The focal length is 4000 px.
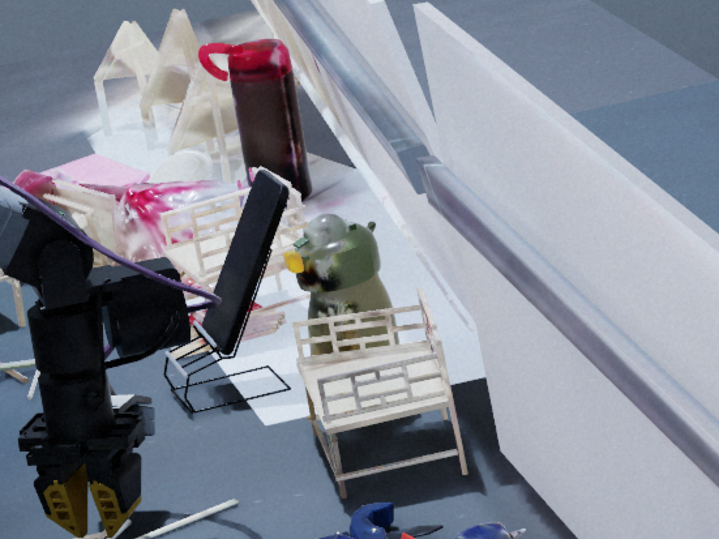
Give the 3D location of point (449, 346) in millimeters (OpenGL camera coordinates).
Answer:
(82, -70, -3655)

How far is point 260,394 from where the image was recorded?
3.611 meters

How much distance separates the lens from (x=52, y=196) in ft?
13.124

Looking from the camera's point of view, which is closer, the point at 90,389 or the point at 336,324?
the point at 90,389

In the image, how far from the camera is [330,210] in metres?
4.109

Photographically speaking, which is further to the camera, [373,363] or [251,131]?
[251,131]

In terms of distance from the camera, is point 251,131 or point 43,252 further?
point 251,131

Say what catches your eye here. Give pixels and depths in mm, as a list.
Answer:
- miniature wooden daybed (399, 385): 3379 mm

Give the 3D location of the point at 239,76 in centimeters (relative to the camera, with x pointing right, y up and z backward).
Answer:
(-12.3, 19.8, -410.8)

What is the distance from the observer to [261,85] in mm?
4103

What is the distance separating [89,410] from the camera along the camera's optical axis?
3.258 meters

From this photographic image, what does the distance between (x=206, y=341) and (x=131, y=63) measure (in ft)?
3.114

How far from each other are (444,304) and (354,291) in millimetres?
300

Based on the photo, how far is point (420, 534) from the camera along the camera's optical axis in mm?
3202

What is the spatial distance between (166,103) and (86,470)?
121.3 centimetres

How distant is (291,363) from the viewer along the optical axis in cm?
367.8

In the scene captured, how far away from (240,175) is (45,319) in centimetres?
106.1

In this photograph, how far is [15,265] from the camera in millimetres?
3206
